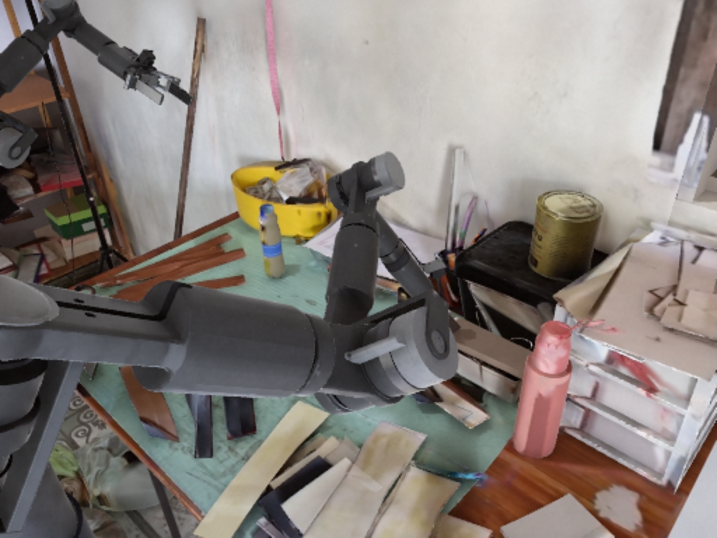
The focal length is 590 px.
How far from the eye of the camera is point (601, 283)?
2.974 ft

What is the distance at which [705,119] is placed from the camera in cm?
91.9

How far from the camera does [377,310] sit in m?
1.26

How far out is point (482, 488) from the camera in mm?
893

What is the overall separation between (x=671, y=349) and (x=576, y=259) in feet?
0.96

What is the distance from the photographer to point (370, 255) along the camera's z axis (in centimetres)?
73.1

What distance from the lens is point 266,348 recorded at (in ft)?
1.49

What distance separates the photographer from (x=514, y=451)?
947 mm

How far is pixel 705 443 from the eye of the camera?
3.114 feet

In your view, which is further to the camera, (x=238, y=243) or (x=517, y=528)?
(x=238, y=243)

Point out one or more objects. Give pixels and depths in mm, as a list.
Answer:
- reddish-brown strip (233,252): 1456 mm
- cream leather strip (297,422): 999 mm
- gold tin can (570,255): 1022 mm

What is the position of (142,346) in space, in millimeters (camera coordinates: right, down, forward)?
(-141, 51, 385)

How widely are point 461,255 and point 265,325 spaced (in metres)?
0.73

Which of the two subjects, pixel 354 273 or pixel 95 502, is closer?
pixel 354 273

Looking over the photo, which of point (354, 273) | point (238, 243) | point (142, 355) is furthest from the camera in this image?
point (238, 243)

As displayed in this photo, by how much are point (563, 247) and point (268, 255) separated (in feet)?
2.08

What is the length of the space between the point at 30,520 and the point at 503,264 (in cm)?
85.2

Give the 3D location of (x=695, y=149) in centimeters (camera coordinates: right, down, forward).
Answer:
(53.9, -19.2, 94.7)
